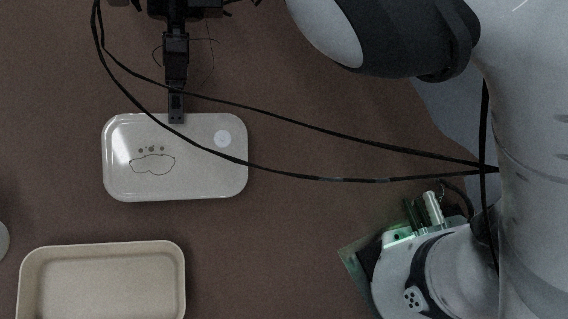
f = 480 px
Could you estimate how far the surface at (54, 95) is from the camera?
[A] 120 cm [B] 25 cm [C] 43 cm [D] 72 cm
Answer: D
Need depth of the surface at (22, 202) from the camera.
[A] 66 cm [B] 137 cm [C] 31 cm
Answer: A
How far do you reckon the surface at (22, 202) is from the surface at (276, 3)?
[A] 53 cm [B] 26 cm [C] 232 cm [D] 111 cm
Answer: A
Depth check: which is nearer the camera, the surface at (276, 3) or the surface at (35, 120)?
[A] the surface at (276, 3) [B] the surface at (35, 120)
Answer: B
Not the pixel distance, the real one: how far is the surface at (125, 278) from the surface at (139, 218)?
[A] 40 cm [B] 9 cm [C] 18 cm
Answer: B
How far back from the lens is the surface at (125, 278)?
[A] 65 cm [B] 101 cm [C] 248 cm [D] 159 cm
Answer: A
Determine whether the surface at (105, 243) is positioned at a distance of less than 90 cm from the camera.
[A] No [B] Yes
Answer: B
